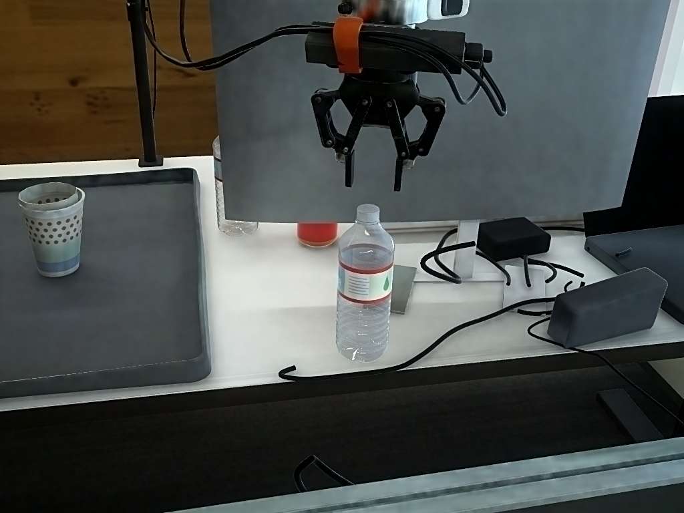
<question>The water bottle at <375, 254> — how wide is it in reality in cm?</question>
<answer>roughly 6.4 cm</answer>
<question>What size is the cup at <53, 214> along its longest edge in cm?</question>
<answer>roughly 13.7 cm</answer>
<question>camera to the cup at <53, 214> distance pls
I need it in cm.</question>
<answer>roughly 96.9 cm</answer>
